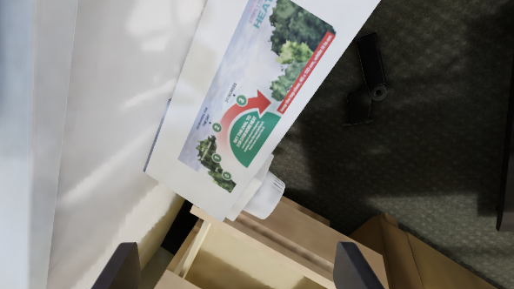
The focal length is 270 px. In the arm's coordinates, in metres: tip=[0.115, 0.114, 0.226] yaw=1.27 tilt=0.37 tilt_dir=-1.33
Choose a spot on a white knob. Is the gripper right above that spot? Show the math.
White knob: pixel (267, 204)
Going straight down, the gripper lands at: (286, 127)
Gap right in the image ≈ -0.015 m
Gap up in the image ≈ -0.111 m
Image right, in the arm's axes = (cos(yaw), sin(yaw)) = (cos(1.27), sin(1.27)) = (0.296, 0.955)
Image up, in the arm's axes = (-sin(yaw), cos(yaw)) = (-0.955, 0.296)
Move = gap right × image right + gap up × image up = -0.015 × (0.296, 0.955) + (-0.111) × (-0.955, 0.296) = (0.102, -0.047) m
New position = tip + move = (0.115, 0.114) + (0.102, -0.047) = (0.217, 0.067) m
Distance to move = √(0.102² + (-0.047)²) = 0.112 m
Lined up (within 0.02 m)? 0.112 ≥ 0.02, so no
